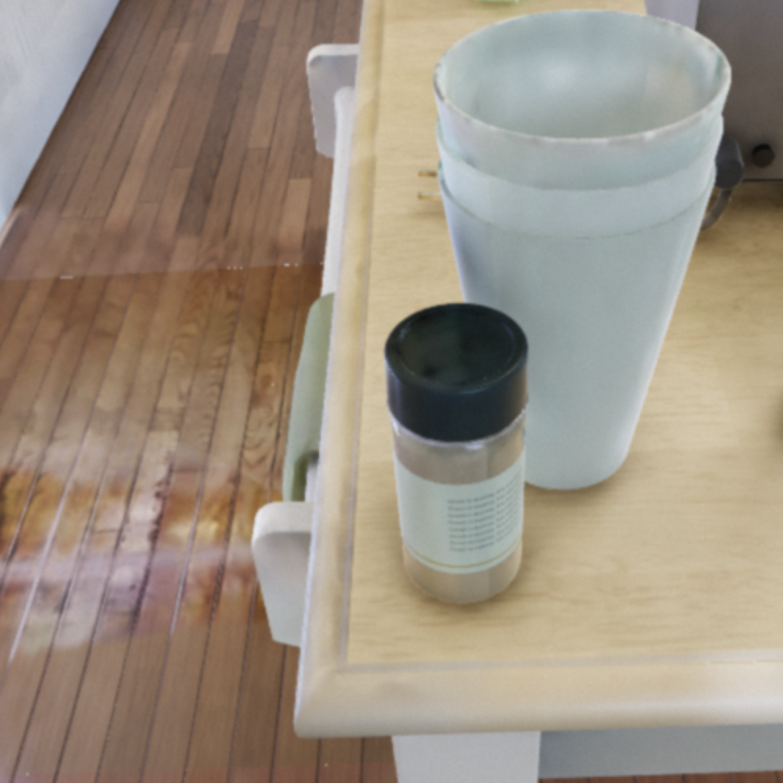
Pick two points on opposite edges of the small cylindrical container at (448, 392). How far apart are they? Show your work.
Real size ≈ 4.3 cm
Edge pixels: (393, 453), (525, 453)
Size in pixels = 525 - 393 = 132 px
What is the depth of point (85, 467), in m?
1.752
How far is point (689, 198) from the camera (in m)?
0.313
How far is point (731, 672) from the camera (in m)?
0.350
